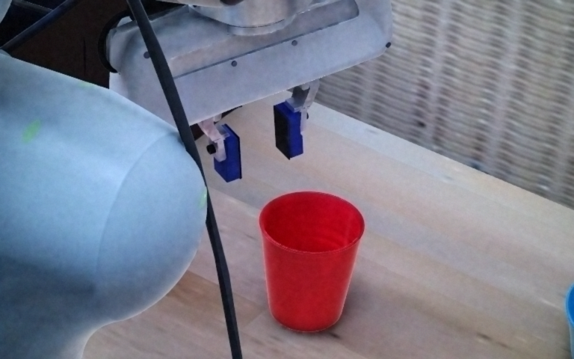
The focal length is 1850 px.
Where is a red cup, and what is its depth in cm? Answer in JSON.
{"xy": [311, 263], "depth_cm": 131.4}
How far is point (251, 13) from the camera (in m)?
1.156
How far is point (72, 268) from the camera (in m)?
0.837
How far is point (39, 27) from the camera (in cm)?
131.4
